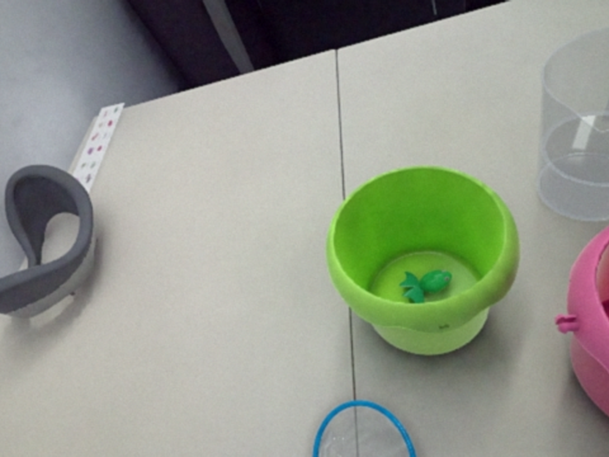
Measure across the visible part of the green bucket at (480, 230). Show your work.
Physical size ~ 11.4 cm
Edges: (347, 196), (492, 304)
Size in pixels = sqrt((492 - 347)**2 + (304 - 196)**2) = 181 px
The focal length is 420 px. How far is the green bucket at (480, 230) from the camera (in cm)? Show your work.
Depth = focal length * physical size / size in pixels = 420 * 11.4 / 181 = 26.5 cm
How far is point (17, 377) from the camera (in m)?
0.421
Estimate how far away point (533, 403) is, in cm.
27.0
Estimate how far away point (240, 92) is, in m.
0.599
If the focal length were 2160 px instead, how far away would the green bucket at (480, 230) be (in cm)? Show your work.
Depth = focal length * physical size / size in pixels = 2160 * 11.4 / 181 = 136.0 cm
